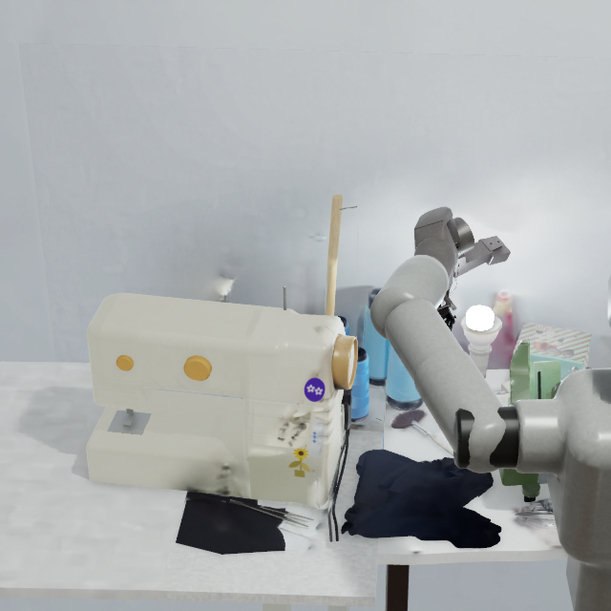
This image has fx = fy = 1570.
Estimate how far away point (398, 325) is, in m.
2.27
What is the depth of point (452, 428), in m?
2.13
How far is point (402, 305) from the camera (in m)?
2.29
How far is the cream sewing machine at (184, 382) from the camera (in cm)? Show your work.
True size ~ 43.9 cm
Edges: (90, 371), (352, 403)
Apparent size = sqrt((352 - 90)**2 + (403 - 371)**2) = 264 px
Distance = focal length * true size / apparent size = 1570 * 43.9 / 264 = 261.1 cm
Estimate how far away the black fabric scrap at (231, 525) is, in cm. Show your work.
True size ~ 16.4 cm
Edges: (179, 525), (280, 525)
Apparent size = 280 - 179 = 101 px
Distance = focal length * true size / apparent size = 1570 * 16.4 / 101 = 254.9 cm
